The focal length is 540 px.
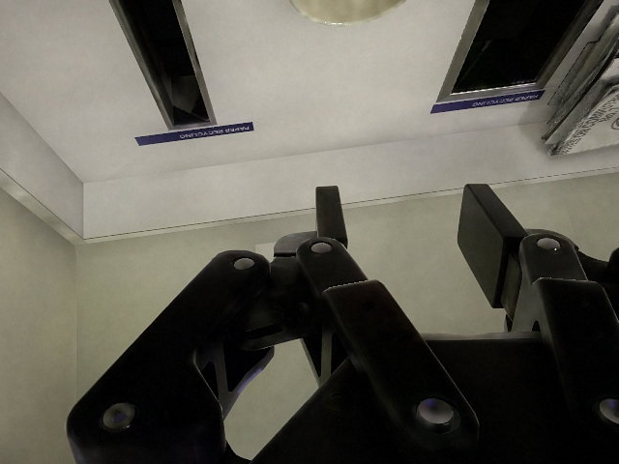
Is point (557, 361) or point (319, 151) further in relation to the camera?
point (319, 151)

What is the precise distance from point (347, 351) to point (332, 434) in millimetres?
17

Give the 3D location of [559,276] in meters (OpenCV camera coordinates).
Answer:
(0.052, 0.009, 0.115)

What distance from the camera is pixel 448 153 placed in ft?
2.989

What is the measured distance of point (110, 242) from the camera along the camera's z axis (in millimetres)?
877

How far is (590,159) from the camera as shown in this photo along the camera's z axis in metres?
0.907

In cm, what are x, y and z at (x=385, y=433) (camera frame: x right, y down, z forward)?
(1.2, 3.1, 8.3)

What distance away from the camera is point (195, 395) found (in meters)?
0.086

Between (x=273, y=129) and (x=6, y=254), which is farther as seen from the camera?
(x=273, y=129)

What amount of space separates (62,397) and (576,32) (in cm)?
85.6

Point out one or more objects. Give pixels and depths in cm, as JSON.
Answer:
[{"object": "pale magazine", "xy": [617, 123], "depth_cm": 81.1}]

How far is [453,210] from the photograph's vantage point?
0.907m

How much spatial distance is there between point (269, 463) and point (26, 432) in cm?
69.2

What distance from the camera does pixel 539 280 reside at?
10.8 cm

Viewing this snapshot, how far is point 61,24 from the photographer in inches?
22.14

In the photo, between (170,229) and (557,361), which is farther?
(170,229)

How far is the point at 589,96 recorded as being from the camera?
755 mm

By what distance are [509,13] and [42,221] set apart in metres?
0.844
